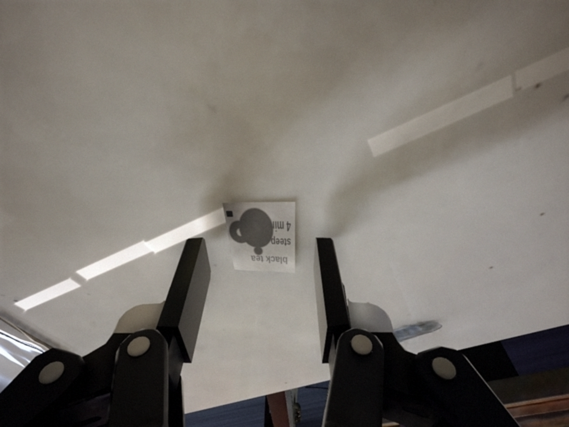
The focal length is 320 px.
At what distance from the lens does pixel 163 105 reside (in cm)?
9.7

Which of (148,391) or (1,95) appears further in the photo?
(1,95)

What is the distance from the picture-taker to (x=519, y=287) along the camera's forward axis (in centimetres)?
15.2

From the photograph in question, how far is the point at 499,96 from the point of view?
9.5cm

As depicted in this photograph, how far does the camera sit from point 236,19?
8.2cm

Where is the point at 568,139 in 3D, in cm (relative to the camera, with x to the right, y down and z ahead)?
(9.2, -2.4, 10.4)

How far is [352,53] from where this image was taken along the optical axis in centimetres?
8.8

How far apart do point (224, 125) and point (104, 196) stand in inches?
2.16

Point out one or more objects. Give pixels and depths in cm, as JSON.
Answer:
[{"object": "small paper scrap", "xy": [254, 232], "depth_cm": 12.7}]

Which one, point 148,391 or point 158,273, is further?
point 158,273

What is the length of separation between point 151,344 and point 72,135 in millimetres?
71

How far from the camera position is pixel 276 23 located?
83 millimetres

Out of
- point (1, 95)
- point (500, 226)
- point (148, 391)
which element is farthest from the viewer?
point (500, 226)

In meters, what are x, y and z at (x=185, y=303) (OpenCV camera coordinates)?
(-0.029, 0.027, 0.095)

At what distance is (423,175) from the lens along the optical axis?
113mm

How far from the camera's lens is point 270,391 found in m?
0.225

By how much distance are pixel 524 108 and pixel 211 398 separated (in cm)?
24.9

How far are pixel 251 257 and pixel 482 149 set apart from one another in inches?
3.70
